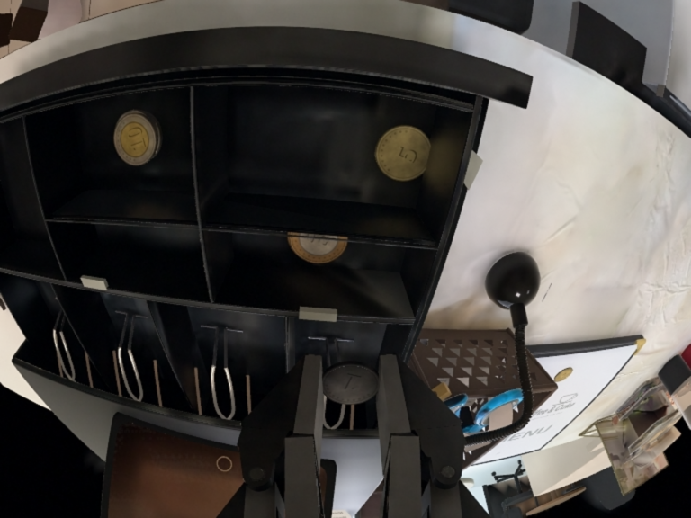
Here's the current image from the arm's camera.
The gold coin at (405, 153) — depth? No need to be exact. Around 0.14 m.
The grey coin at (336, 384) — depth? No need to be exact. Around 0.12 m.
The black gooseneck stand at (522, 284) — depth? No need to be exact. Around 0.19 m.
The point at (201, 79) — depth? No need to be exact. Around 0.08 m.
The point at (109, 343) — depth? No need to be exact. Around 0.19 m.
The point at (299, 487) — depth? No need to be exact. Around 0.06 m.
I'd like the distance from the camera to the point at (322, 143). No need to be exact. Around 0.13 m.
